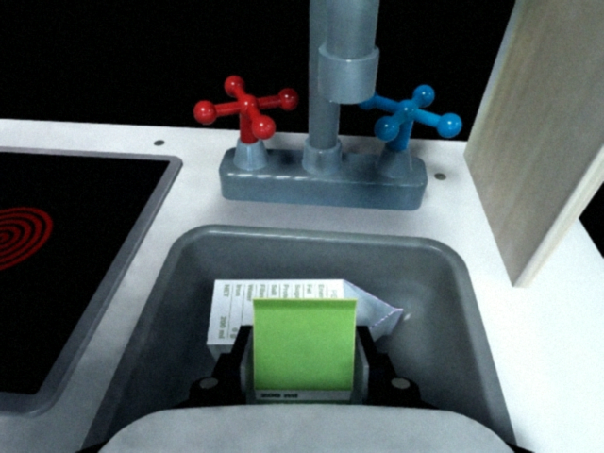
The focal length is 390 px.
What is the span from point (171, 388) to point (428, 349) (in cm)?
14.2

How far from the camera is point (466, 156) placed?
10.88 inches

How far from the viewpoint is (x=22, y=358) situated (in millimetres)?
167

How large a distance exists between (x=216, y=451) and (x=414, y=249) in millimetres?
162

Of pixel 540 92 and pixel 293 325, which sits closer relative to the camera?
pixel 293 325

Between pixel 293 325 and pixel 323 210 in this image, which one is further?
pixel 323 210

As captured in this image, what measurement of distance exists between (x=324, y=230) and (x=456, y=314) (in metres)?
0.084

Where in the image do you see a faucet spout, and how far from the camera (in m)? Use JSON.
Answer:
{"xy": [331, 47], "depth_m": 0.132}

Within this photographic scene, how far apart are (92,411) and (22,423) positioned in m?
0.026

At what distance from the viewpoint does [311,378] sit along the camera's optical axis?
14.3cm

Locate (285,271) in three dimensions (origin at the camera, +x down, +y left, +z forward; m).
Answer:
(0.028, 0.010, 0.238)

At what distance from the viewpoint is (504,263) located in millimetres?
208

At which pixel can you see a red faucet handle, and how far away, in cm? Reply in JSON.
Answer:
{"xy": [261, 128], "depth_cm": 19.7}

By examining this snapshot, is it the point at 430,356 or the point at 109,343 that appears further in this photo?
the point at 430,356

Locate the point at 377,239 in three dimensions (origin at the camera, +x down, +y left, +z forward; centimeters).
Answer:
(0.7, -4.2, 21.9)

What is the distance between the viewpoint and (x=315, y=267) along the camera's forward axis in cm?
23.4

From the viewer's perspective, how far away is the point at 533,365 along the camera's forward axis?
0.168 meters

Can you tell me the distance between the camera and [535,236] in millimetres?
179

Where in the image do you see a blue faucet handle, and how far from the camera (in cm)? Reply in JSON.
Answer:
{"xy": [425, 94], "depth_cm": 22.1}

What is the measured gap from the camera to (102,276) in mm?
199
